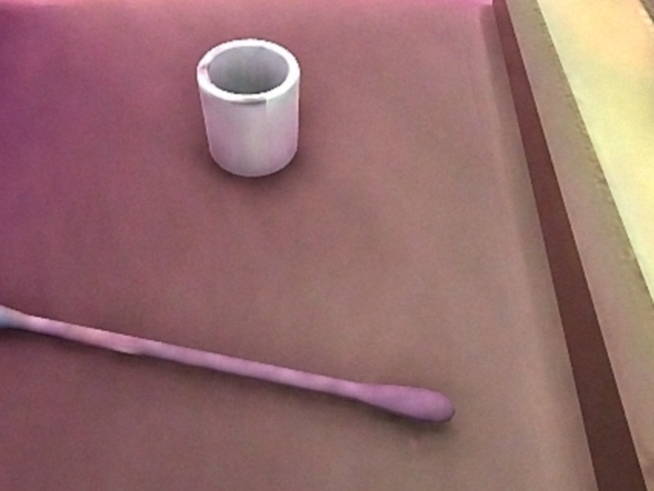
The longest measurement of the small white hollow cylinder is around 2.3 centimetres.
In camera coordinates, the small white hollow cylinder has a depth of 10.2 centimetres.
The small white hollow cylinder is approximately 1.5 centimetres in width.
